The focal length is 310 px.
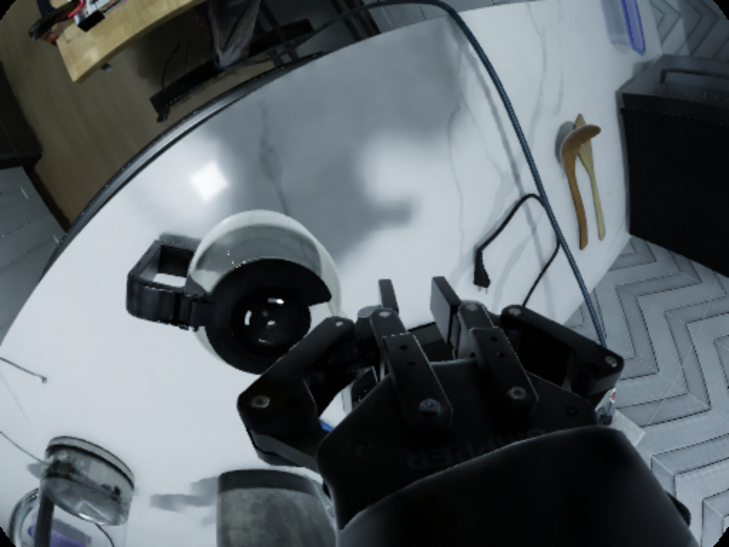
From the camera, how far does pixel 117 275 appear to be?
0.736 ft

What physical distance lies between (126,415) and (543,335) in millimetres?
431

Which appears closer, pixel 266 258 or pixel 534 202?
pixel 266 258

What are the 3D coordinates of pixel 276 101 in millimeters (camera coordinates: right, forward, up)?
(-77, 232, 150)

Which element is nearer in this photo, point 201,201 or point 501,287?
point 201,201

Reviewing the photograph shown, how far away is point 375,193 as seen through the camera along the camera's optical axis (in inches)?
11.87

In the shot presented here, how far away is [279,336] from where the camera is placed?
0.204m

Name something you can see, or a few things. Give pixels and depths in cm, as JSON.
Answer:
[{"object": "glass coffee pot", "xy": [259, 295], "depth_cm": 19.1}, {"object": "brown wooden spoon", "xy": [570, 157], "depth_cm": 39.6}, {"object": "black power cord", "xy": [481, 275], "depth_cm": 38.2}, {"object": "clear plastic lunch box", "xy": [620, 39], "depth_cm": 32.4}, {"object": "clear kettle", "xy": [107, 485], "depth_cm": 23.1}]

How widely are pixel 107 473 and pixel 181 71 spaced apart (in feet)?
3.879

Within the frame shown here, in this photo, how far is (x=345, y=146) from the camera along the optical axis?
0.271 metres

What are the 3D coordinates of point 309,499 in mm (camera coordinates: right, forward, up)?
(-85, 378, -349)

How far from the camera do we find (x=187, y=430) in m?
0.313

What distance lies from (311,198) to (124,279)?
0.657ft

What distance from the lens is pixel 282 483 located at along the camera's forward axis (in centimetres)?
37.3

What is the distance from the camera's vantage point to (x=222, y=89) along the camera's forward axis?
887mm

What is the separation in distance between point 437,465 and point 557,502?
0.037 metres

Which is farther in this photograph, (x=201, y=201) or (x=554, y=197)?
(x=554, y=197)

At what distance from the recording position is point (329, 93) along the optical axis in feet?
0.806
